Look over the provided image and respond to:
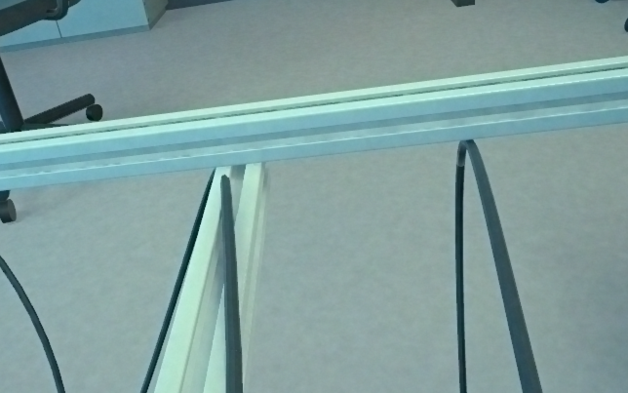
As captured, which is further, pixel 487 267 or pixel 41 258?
pixel 41 258

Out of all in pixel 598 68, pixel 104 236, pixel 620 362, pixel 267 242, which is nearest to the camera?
pixel 598 68

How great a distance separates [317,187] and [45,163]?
1125 millimetres

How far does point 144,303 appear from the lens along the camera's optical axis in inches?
42.94

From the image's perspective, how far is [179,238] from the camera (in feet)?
4.13

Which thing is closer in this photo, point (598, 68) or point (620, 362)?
point (598, 68)

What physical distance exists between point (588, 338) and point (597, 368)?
0.05m

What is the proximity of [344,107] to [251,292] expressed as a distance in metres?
0.08

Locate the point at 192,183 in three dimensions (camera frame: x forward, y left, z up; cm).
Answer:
(145.8, 29.9, 3.1)

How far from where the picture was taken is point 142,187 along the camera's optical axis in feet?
4.83

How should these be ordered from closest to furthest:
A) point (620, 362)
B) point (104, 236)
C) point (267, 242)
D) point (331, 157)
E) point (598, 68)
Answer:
point (598, 68), point (620, 362), point (267, 242), point (104, 236), point (331, 157)

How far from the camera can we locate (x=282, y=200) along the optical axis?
4.412 feet

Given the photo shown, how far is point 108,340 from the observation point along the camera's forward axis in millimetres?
1017

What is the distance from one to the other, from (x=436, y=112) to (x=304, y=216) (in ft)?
3.42

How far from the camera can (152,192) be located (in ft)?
4.74

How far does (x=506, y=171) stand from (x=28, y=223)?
1098mm

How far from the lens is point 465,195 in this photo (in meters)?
1.28

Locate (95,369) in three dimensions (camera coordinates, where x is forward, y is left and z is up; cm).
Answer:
(96.5, 35.5, -27.9)

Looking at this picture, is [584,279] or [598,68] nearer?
[598,68]

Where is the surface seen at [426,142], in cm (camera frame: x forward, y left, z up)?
(24.7, -4.5, 2.2)

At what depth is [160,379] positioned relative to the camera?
0.511ft

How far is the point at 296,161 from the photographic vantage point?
149.5cm

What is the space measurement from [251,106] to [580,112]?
0.13 m
